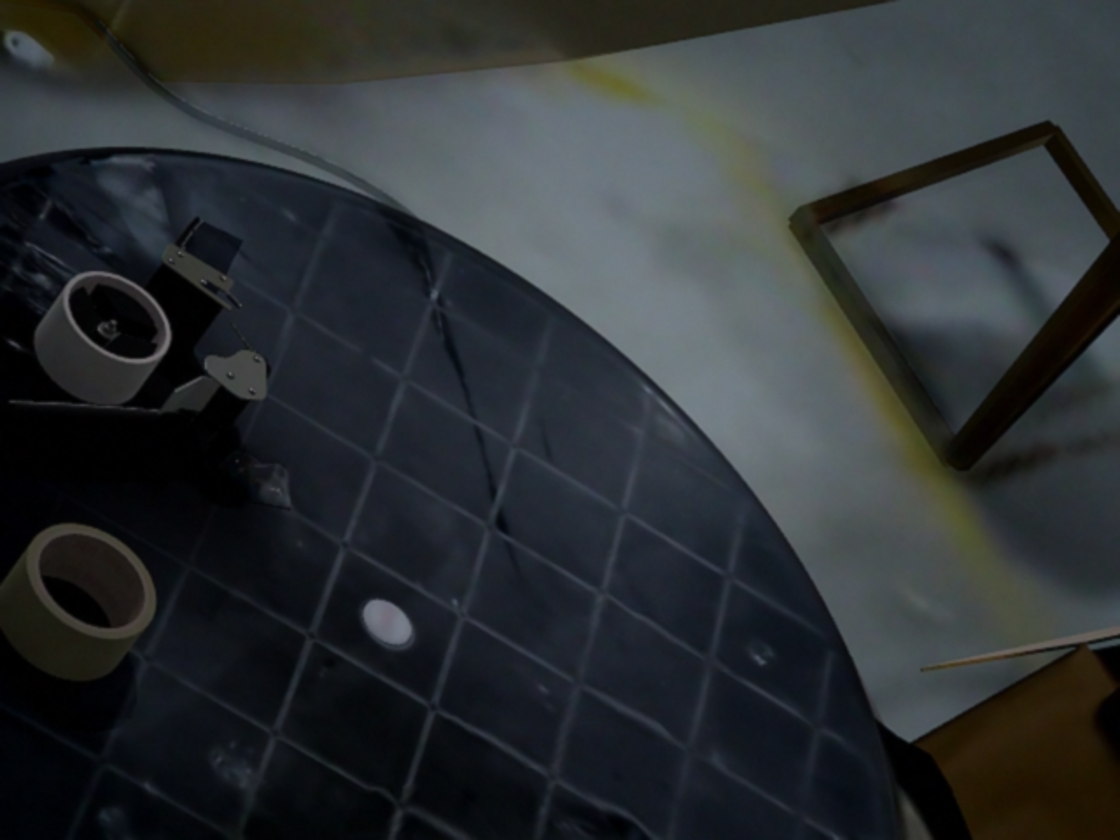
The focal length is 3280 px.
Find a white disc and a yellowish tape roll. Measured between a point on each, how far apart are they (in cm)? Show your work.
White disc: pixel (389, 620), depth ≈ 235.3 cm
Yellowish tape roll: pixel (130, 602), depth ≈ 218.9 cm
Offset across the image ≈ 16.6 cm
Depth offset = 235.3 − 218.9 = 16.4 cm
Distance = √(offset across the image² + depth offset²) = √(16.6² + 16.4²) = 23.3 cm
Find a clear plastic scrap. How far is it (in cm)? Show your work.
Location: (259, 480)
Edge pixels: (217, 468), (288, 489)
Size in pixels = √((288 − 217)² + (489 − 468)²) = 74 px
Real size ≈ 5.5 cm
Distance from the camera = focal length × real size / size in pixels = 3280 × 5.5 / 74 = 243.8 cm
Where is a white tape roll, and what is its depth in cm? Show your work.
Location: (86, 380)
Edge pixels: (54, 304), (150, 372)
Size in pixels = √((150 − 54)² + (372 − 304)²) = 118 px
Real size ≈ 8.3 cm
Distance from the camera = focal length × real size / size in pixels = 3280 × 8.3 / 118 = 230.7 cm
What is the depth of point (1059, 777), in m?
3.163
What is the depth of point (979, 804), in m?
3.175
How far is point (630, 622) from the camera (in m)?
2.497
